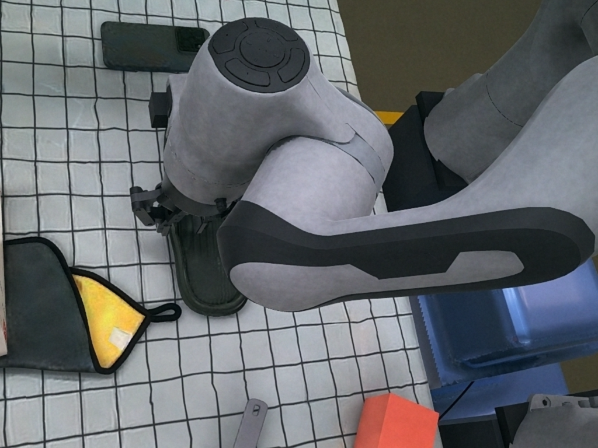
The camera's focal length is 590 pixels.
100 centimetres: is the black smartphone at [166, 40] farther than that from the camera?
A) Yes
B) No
B
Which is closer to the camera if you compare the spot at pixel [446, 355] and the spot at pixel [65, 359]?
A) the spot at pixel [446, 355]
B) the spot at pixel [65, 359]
B
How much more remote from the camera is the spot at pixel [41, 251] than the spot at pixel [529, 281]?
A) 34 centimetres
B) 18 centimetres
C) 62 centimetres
A
